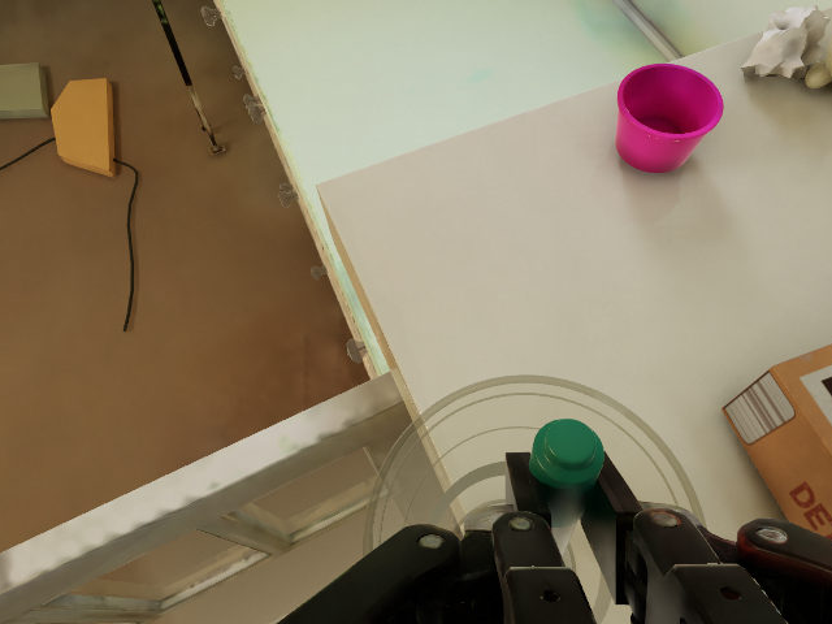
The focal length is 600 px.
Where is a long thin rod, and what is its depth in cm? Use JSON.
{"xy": [195, 100], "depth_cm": 163.0}
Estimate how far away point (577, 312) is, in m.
0.304
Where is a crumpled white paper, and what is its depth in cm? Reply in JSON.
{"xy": [776, 48], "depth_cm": 35.2}
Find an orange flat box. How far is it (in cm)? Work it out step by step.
Location: (99, 155)
Opposite edges: (54, 130), (113, 127)
Size in the image = √((113 - 54)² + (130 - 127)²) = 59 px
Actual size ≈ 17.1 cm
Depth = focal length · actual size / size in the image = 600 · 17.1 / 59 = 173.9 cm
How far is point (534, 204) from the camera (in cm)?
33.6
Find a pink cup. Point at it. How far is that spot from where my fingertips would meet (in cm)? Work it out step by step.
Where the fingertips would meet: at (554, 487), depth ≈ 16.6 cm
Pink cup: at (648, 138), depth ≈ 31.6 cm
Ahead = object depth - fingertip depth = 31.6 - 16.6 = 15.0 cm
Right of the fingertips ≈ 7.7 cm
Down from the fingertips ≈ -14.1 cm
Distance = √(ahead² + right² + down²) = √(15.0² + 7.7² + (-14.1)²) = 22.0 cm
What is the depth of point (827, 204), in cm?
33.3
